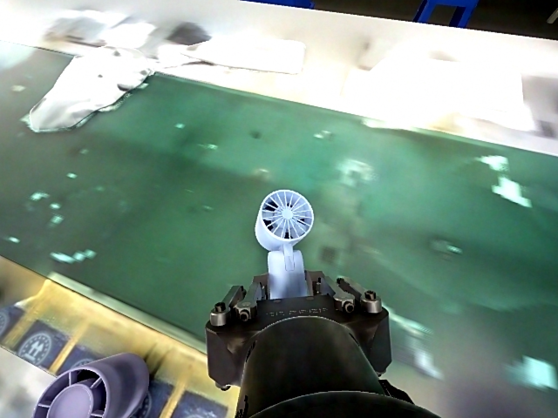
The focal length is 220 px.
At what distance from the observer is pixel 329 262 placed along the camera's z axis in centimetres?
26.6

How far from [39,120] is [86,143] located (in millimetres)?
106

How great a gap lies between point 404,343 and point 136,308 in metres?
0.286

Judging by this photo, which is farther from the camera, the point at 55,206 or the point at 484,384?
the point at 55,206

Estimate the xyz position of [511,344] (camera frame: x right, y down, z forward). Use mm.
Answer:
(232, 136, 222)

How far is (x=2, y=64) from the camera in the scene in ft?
1.651

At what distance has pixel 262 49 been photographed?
0.469 m

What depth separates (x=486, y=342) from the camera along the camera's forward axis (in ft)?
0.731

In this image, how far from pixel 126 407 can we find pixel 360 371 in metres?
0.217

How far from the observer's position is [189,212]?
0.997ft

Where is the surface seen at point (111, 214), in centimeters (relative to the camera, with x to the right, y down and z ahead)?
(-23.1, 0.8, 30.5)

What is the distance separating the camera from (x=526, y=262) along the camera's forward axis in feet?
0.856

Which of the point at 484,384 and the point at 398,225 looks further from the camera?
the point at 398,225

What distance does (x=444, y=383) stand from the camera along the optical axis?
8.18 inches

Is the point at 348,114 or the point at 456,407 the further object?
the point at 348,114

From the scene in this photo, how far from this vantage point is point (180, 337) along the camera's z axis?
0.231 m

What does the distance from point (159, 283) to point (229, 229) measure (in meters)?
0.101
